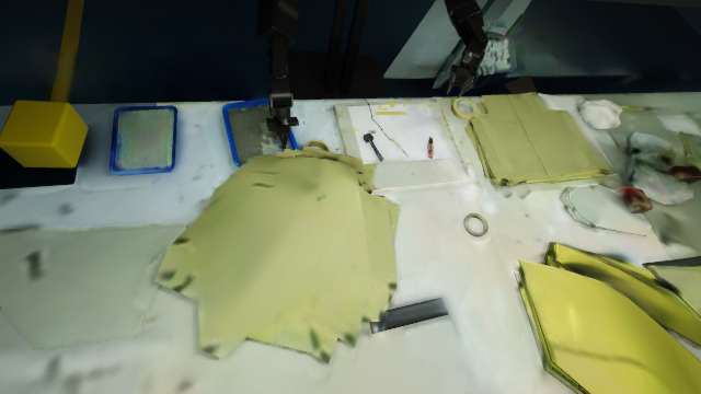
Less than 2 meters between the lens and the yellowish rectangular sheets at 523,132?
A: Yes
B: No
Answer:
A: Yes
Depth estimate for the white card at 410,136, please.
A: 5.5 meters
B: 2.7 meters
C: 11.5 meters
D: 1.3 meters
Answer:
D: 1.3 meters
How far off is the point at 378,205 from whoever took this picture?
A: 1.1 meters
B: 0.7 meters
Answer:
A: 1.1 meters
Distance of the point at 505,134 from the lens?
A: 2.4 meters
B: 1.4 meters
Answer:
B: 1.4 meters
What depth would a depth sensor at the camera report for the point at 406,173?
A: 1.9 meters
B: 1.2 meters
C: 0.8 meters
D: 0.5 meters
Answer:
B: 1.2 meters
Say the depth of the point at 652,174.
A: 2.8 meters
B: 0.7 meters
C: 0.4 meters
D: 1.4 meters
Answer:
D: 1.4 meters
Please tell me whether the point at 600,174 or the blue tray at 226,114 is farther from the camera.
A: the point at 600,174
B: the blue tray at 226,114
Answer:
A: the point at 600,174
